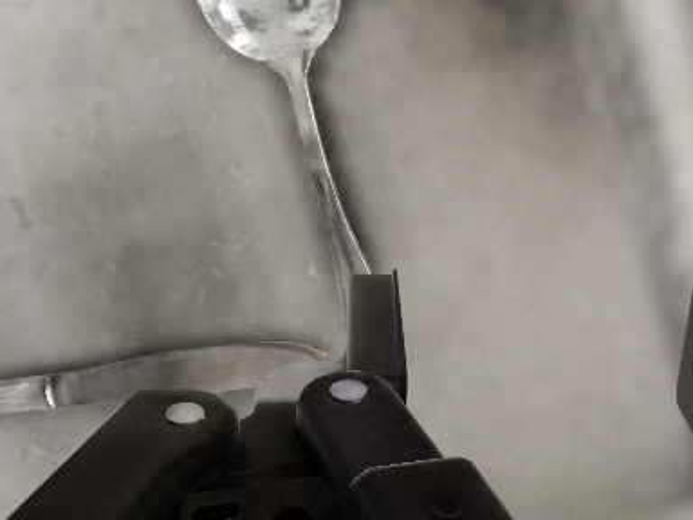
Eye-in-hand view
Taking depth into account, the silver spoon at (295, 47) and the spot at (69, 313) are twelve centimetres apart.
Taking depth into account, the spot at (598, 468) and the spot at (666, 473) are two centimetres apart.
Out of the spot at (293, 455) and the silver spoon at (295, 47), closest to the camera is the spot at (293, 455).
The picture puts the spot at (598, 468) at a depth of thirty-six centimetres.
